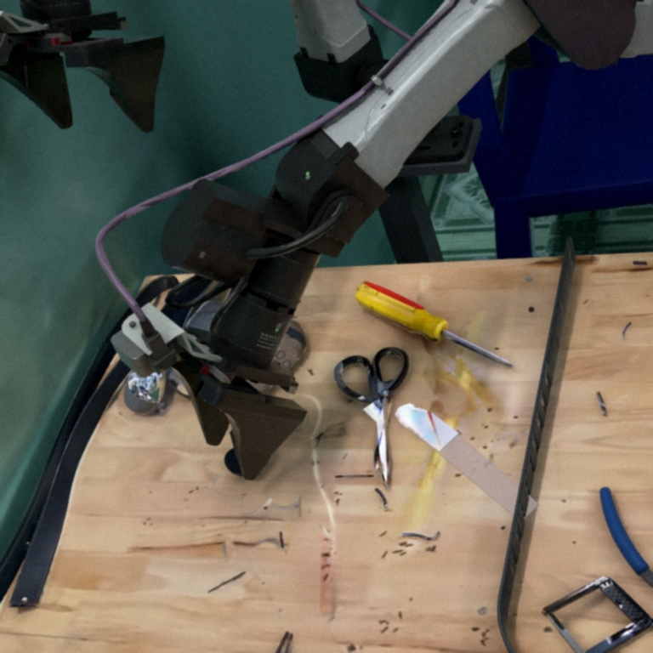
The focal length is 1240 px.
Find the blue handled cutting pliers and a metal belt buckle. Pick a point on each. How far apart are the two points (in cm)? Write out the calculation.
Blue handled cutting pliers: pixel (617, 528), depth ≈ 94.4 cm
Metal belt buckle: pixel (612, 594), depth ≈ 90.4 cm
Gap in the image plane ≈ 4.4 cm
Depth gap = 94.4 - 90.4 = 4.0 cm
Straight-line distance = √(gap in the image plane² + depth gap²) = √(4.4² + 4.0²) = 5.9 cm
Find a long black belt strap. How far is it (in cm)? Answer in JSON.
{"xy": [84, 414], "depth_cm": 121.2}
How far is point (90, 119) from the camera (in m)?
1.301
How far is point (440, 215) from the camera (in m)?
2.179
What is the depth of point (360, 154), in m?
0.972
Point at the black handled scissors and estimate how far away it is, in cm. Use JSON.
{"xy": [383, 462], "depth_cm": 107.0}
